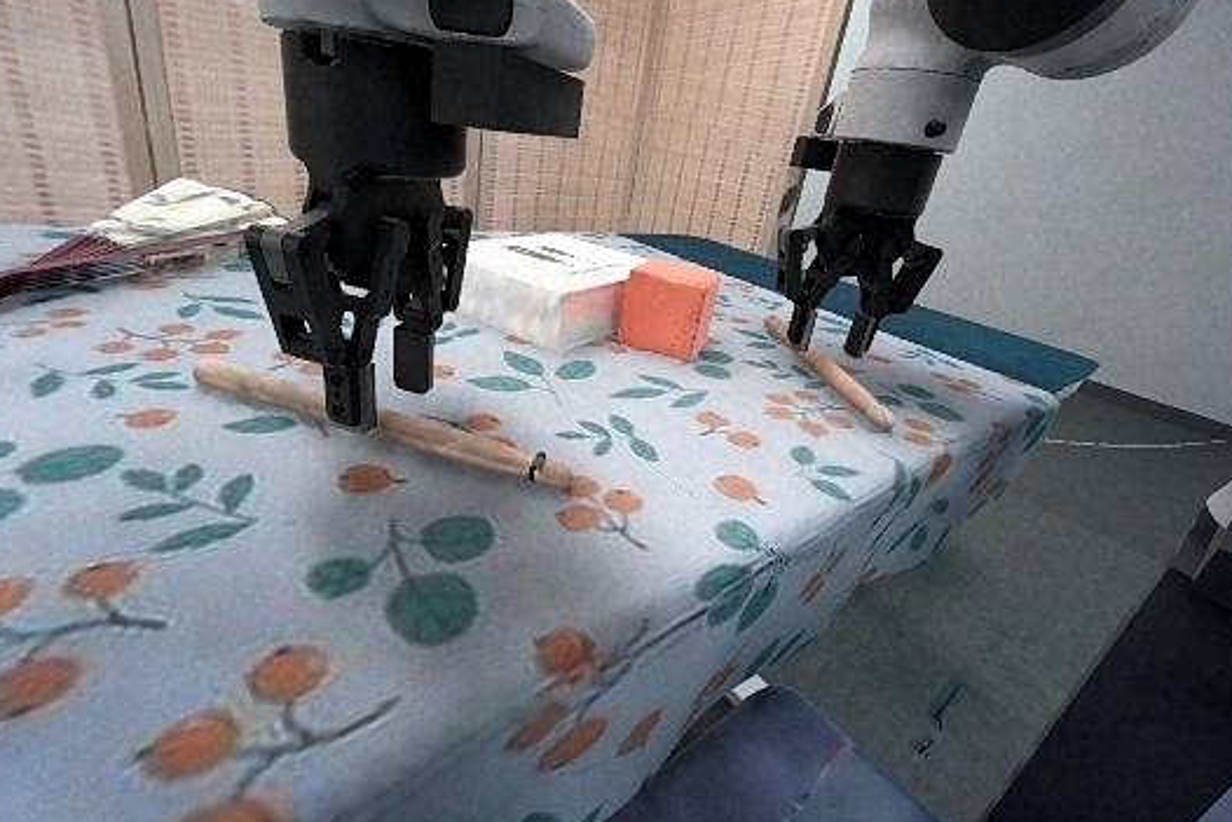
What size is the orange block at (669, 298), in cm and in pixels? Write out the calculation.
True size: about 8.7 cm
Opposite edges: (656, 353), (678, 262)
Apparent size = sqrt((678 - 656)^2 + (353 - 262)^2) = 94 px
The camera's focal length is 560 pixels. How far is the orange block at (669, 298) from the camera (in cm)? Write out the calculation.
Distance = focal length * true size / apparent size = 560 * 8.7 / 94 = 51.8 cm
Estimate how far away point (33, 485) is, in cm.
24.2
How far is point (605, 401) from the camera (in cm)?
39.6
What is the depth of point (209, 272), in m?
0.53
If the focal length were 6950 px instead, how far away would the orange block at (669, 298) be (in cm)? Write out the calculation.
Distance = focal length * true size / apparent size = 6950 * 8.7 / 94 = 643.2 cm
